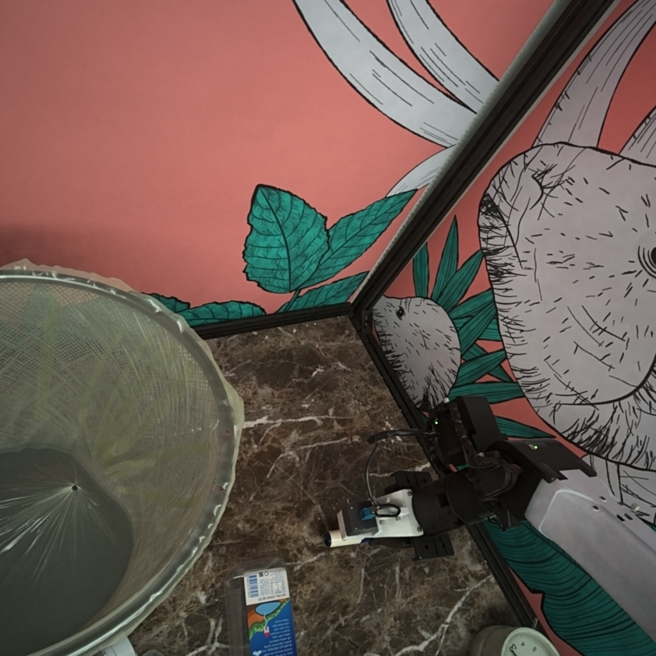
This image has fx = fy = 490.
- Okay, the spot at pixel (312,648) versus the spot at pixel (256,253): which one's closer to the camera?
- the spot at pixel (312,648)
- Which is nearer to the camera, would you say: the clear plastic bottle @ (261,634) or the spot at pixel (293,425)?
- the clear plastic bottle @ (261,634)
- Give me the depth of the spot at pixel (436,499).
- 541 mm
